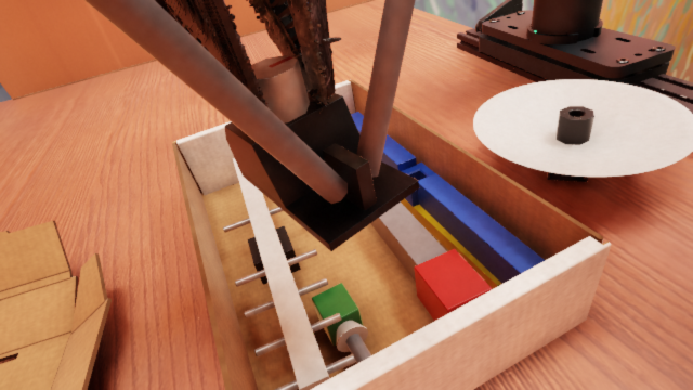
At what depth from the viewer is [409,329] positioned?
0.223 m

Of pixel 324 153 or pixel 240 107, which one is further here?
pixel 324 153

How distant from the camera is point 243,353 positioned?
21.3cm

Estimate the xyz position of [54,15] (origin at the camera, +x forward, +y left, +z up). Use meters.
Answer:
(0.711, 0.520, 0.319)

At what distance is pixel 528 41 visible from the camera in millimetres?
424

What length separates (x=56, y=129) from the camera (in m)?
0.588

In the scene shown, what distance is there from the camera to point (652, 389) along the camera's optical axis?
0.181 metres

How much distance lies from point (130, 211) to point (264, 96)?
29.5 cm

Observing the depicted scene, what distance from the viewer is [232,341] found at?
0.646ft

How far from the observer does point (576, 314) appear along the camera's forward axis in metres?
0.201

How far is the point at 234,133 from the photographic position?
0.151m

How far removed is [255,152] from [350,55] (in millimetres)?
518

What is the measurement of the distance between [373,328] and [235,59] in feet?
0.540

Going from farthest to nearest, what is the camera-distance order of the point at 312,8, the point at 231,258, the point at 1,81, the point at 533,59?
the point at 1,81
the point at 533,59
the point at 231,258
the point at 312,8

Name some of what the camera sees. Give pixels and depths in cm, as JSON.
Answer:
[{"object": "round disc", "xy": [654, 122], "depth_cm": 27.2}, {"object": "knobbed black block", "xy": [318, 185], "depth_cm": 12.8}, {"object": "white bar", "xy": [288, 307], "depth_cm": 21.1}]

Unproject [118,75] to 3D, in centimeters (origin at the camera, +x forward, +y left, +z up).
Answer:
(76.5, 43.7, 23.0)

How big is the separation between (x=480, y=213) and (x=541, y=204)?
0.042m

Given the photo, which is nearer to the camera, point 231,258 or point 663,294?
point 663,294
